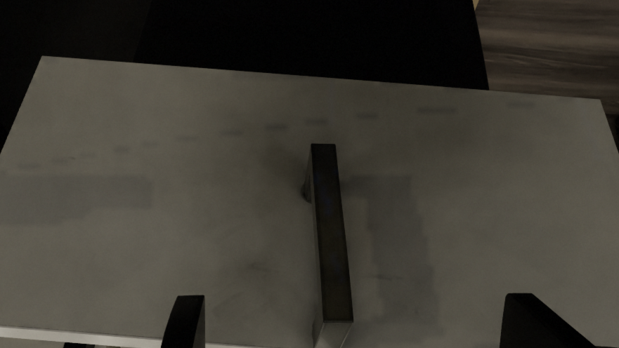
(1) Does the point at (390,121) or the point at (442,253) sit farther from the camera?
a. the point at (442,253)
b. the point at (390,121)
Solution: b
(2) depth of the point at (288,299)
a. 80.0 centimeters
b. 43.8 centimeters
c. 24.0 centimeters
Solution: c
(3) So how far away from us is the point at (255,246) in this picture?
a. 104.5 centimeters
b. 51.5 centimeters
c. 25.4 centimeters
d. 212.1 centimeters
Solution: c
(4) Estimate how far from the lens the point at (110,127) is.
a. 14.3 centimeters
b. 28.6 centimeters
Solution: b
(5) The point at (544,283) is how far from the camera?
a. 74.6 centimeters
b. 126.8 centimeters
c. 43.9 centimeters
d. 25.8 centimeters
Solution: d
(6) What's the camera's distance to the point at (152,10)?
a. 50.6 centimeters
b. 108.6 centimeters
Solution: a
